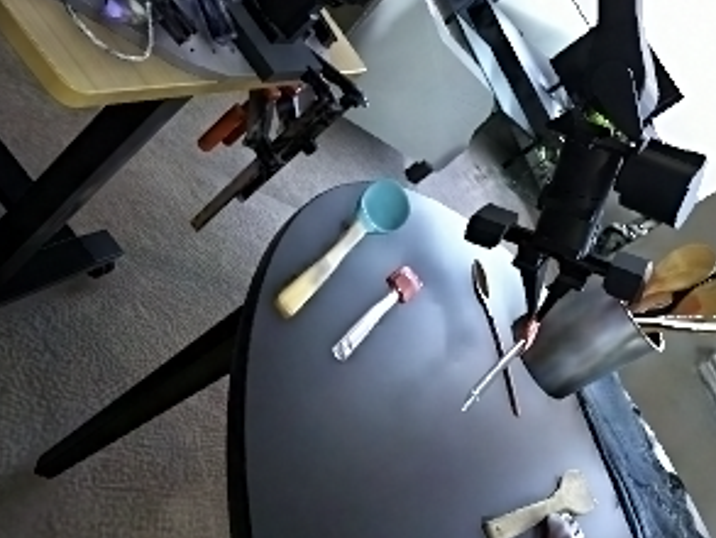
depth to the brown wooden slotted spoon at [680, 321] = 85.8 centimeters
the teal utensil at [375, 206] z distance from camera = 82.7 centimeters
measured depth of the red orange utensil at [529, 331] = 73.3 centimeters
